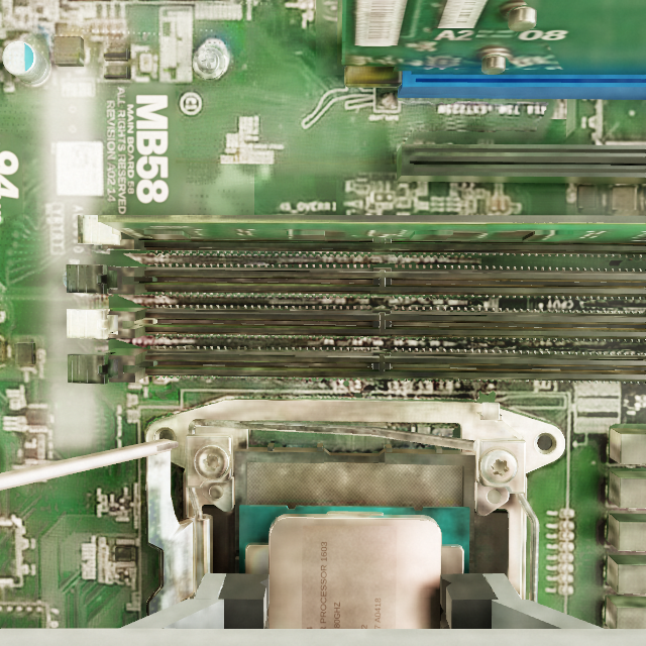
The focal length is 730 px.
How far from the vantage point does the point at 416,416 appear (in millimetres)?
180

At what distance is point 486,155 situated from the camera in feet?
0.55

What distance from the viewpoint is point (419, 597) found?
16.2 cm

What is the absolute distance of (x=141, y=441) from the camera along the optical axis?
0.18 metres

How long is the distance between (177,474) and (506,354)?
0.09 metres

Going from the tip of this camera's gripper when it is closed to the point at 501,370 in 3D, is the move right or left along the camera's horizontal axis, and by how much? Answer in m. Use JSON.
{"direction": "right", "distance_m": 0.036}

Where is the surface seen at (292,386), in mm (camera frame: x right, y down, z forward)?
(-8, 16, 182)

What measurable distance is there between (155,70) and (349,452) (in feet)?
0.35

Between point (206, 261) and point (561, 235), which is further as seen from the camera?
point (206, 261)

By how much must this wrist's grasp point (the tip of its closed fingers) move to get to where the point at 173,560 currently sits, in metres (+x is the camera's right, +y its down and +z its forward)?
(-0.043, -0.008, 0.006)

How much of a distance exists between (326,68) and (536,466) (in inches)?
4.37

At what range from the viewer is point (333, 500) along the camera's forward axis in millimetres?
180

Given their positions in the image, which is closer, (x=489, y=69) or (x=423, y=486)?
(x=489, y=69)

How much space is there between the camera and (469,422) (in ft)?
0.59

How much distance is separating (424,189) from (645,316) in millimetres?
62

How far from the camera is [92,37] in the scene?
0.18 m

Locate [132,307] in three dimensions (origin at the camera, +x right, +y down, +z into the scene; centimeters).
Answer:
(-4.8, -0.4, 18.2)

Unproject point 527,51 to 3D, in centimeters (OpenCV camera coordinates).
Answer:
(4.3, -5.7, 15.2)

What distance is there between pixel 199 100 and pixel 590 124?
96 mm

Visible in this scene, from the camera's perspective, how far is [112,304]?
182mm

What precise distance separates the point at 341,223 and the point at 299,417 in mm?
55

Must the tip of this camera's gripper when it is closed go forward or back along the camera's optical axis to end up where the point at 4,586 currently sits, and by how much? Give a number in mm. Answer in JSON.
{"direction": "forward", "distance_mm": 19}

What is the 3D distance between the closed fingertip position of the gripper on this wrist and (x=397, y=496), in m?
0.03

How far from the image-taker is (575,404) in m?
0.18
